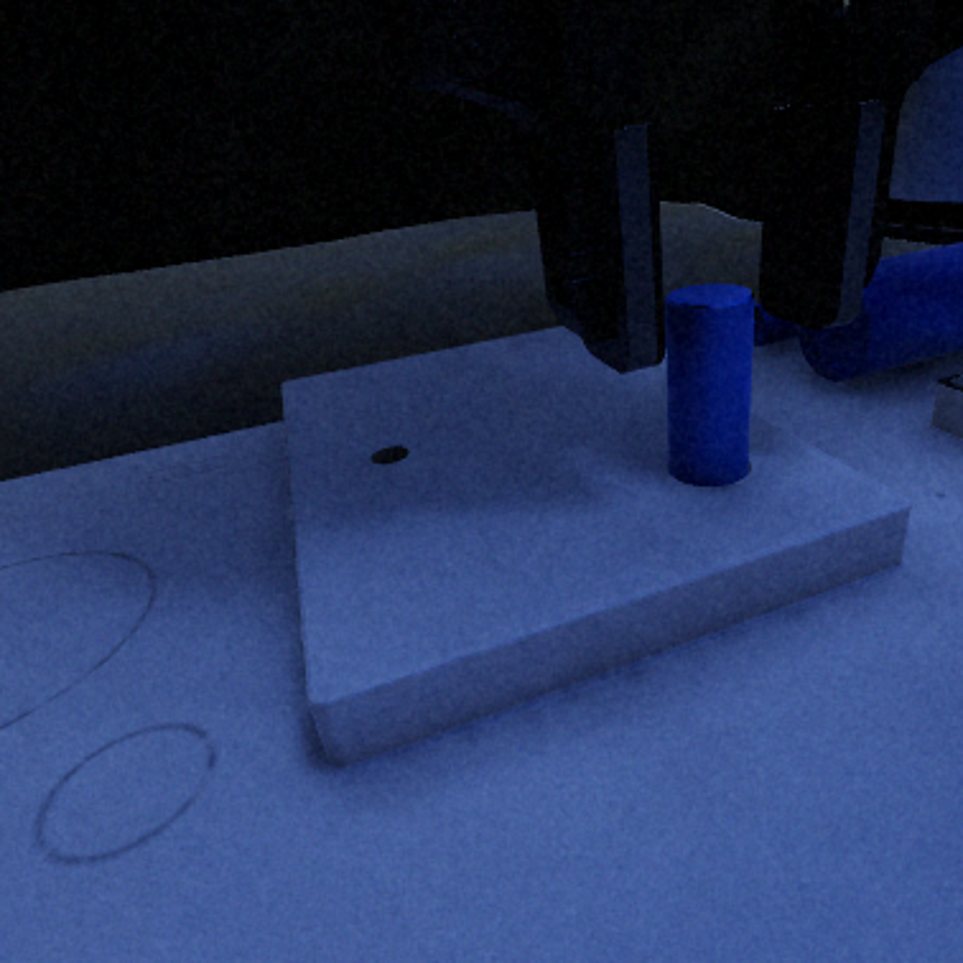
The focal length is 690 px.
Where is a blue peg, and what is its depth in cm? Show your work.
Location: (699, 398)
Edges: (709, 285), (709, 485)
Size in the image = 485 - 285 = 200 px
Real size ≈ 3.8 cm
Distance = focal length * real size / size in the image = 690 * 3.8 / 200 = 13.1 cm
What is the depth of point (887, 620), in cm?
11.7
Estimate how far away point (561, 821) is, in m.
0.09
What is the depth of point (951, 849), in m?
0.08
